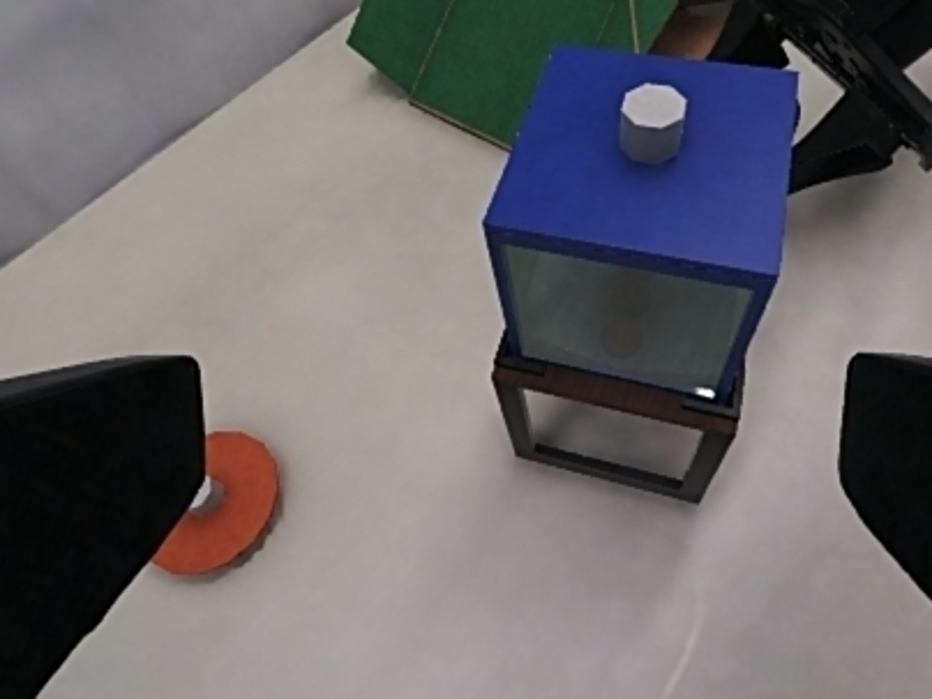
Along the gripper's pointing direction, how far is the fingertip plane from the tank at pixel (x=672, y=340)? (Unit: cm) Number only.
11.2

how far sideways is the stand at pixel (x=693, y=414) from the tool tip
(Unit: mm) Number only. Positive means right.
63

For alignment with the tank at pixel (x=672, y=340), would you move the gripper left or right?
right

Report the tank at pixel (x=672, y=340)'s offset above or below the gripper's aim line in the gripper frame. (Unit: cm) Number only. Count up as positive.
-2.2

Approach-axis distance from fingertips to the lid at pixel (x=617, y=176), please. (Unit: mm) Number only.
103

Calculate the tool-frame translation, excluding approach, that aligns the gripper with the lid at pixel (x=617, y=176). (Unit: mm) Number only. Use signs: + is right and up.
[27, 32]

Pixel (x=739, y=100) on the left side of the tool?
No

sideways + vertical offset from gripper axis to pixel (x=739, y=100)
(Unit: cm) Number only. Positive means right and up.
[6.9, 5.6]

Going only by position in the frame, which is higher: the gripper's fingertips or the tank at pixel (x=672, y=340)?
The tank at pixel (x=672, y=340)

